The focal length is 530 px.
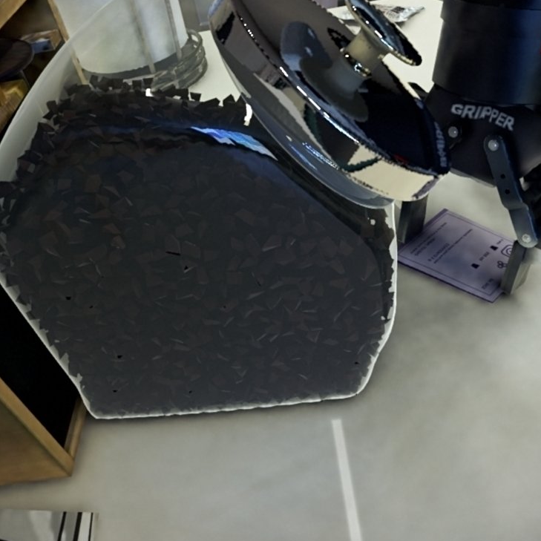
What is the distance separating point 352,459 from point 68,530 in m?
0.147

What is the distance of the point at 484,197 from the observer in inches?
15.97

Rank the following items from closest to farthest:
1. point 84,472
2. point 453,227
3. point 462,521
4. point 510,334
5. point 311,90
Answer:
point 311,90
point 462,521
point 84,472
point 510,334
point 453,227

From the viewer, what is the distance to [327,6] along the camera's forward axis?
41.22 inches

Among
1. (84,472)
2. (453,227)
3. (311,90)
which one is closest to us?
(311,90)

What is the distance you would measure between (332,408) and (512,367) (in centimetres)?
10.5

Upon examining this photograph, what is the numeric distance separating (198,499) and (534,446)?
0.564 feet

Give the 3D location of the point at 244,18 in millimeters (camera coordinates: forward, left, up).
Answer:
(194, 10, 93)

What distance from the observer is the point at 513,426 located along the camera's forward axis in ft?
0.891

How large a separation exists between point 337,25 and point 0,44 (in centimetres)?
22.8

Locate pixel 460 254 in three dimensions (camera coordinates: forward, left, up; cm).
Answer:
(35.9, -13.0, 1.1)

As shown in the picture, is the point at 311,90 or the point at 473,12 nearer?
the point at 311,90

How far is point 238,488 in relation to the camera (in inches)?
10.63

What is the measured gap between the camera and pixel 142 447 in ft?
0.971

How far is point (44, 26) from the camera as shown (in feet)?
1.184

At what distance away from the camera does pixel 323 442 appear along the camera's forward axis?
0.281m

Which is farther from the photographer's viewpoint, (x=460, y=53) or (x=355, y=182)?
(x=460, y=53)

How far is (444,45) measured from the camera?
27.2 centimetres

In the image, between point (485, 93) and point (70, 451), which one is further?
point (70, 451)

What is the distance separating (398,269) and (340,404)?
0.372 feet

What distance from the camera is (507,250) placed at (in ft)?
1.171

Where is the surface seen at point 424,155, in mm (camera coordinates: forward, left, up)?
(221, -65, 48)

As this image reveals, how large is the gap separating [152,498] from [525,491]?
7.26 inches
